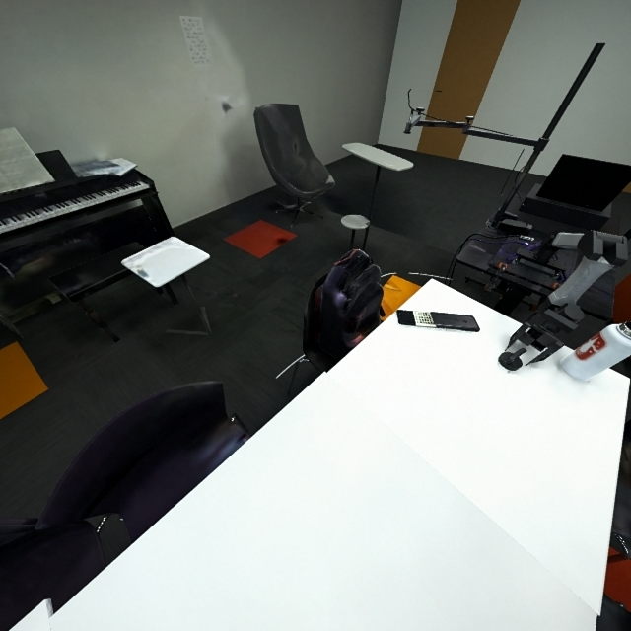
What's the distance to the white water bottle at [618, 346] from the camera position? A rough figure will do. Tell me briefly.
I'd estimate 74 cm.
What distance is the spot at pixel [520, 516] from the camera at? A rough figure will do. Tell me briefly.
The depth is 60 cm.
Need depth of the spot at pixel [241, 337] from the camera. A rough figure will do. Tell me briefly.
The spot at pixel [241, 337] sits about 185 cm away.
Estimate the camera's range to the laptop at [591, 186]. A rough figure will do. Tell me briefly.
135 cm.
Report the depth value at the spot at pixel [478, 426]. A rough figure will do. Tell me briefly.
I'd say 74 cm.
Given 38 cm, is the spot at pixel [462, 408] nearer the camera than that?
No
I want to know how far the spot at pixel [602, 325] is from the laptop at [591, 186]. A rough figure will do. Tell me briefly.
134 cm
